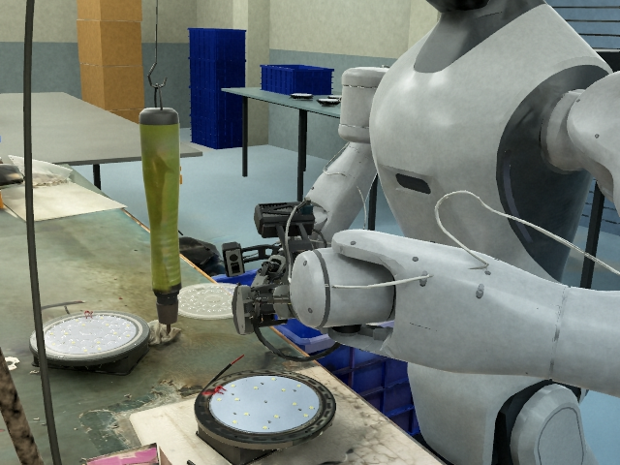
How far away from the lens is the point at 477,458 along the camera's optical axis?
1020mm

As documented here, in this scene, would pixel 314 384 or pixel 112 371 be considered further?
pixel 112 371

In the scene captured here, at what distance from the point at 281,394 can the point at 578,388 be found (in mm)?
481

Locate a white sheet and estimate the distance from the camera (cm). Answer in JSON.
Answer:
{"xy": [60, 205], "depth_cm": 219.3}

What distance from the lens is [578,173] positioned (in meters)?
0.856

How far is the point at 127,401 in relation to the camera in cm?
109.2

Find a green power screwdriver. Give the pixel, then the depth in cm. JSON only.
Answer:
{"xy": [167, 245], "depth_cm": 79.3}

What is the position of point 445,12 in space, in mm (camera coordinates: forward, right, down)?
(909, 177, -289)

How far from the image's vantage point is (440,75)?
0.871 metres

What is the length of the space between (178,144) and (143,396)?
50.6 centimetres

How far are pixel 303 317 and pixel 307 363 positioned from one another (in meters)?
0.604

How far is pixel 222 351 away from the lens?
4.161ft

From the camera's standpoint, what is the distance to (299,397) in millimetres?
1009

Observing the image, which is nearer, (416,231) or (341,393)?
(416,231)

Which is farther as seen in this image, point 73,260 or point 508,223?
point 73,260

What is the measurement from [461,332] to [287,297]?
0.211 m

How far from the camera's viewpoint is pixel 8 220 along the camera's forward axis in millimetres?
2038

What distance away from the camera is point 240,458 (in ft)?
3.007

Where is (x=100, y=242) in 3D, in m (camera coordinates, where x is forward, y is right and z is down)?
(1.860, -0.563, 0.027)
